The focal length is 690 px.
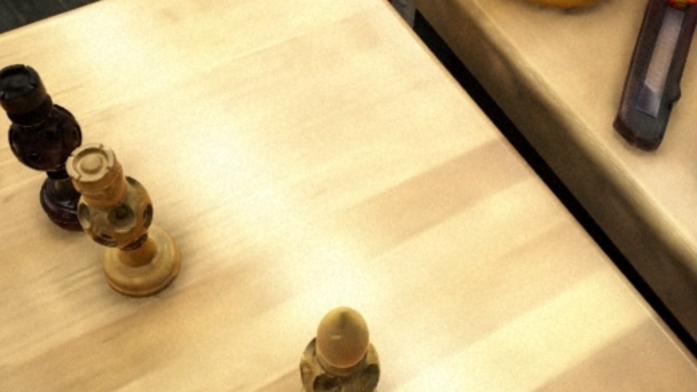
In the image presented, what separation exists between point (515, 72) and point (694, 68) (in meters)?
0.092

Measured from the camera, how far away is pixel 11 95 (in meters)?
0.235

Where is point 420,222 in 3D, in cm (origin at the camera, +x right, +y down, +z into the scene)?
(3.2, 1.2, 29.9)

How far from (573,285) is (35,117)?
21.8cm

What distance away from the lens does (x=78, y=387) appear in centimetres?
25.9

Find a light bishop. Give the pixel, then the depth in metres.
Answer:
(341, 365), 0.194 metres

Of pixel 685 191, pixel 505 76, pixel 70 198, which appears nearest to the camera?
pixel 70 198

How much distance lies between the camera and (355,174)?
0.312 metres

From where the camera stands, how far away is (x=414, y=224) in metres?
0.298

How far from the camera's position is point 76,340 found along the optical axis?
269 millimetres

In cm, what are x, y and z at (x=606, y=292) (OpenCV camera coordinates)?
(10.7, 4.0, 28.2)

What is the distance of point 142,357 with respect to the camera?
0.266 metres

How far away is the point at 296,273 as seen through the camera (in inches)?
11.23

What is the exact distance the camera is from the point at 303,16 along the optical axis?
366mm

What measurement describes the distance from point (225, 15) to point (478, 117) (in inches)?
5.72

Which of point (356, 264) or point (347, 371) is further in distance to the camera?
point (356, 264)

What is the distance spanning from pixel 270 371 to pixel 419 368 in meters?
0.057

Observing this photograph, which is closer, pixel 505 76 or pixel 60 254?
pixel 60 254

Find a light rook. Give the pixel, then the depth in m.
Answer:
[105, 206], 0.231 m
